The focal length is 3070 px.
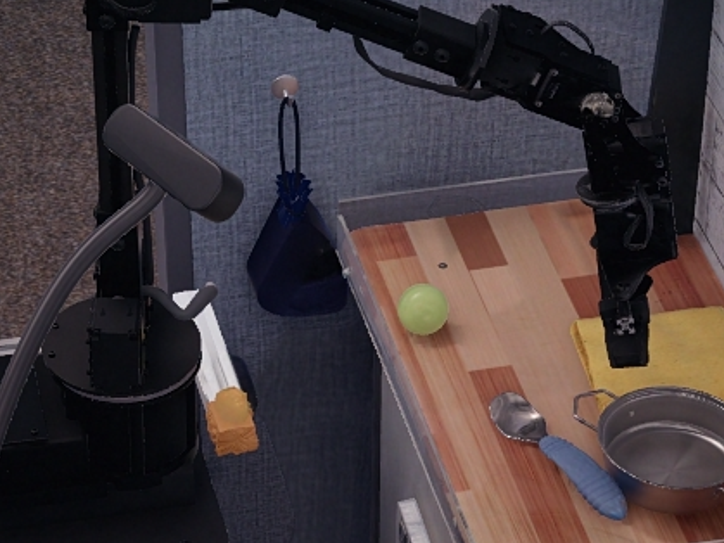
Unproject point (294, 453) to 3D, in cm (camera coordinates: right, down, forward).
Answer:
(-5.1, 13.8, 232.3)

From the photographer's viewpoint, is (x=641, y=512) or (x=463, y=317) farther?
(x=463, y=317)

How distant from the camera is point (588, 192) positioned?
181.0 centimetres

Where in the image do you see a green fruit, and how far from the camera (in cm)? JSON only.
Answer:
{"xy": [420, 317], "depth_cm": 207.3}

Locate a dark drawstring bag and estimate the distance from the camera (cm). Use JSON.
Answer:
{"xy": [304, 268], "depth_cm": 218.4}

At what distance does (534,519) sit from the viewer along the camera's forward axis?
1.945 m

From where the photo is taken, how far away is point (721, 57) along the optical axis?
2.071 metres

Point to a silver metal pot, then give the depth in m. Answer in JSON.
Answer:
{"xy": [662, 445], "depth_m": 2.002}

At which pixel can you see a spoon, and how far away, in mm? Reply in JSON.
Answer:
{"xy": [515, 426], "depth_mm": 2014}

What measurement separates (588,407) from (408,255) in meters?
0.202

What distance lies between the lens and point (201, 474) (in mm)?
1957

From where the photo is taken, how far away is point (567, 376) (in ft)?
6.755

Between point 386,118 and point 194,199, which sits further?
point 386,118

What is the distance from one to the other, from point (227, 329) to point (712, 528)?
0.457 m

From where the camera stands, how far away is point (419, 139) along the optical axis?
2.198 m

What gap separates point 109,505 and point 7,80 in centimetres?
142.3

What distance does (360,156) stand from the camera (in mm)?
2192

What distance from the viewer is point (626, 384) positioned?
2.043 metres

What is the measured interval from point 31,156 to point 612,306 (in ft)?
4.740

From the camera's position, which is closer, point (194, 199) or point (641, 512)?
point (194, 199)

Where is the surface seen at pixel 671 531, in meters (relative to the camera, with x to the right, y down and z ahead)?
(0.195, 0.164, 1.937)
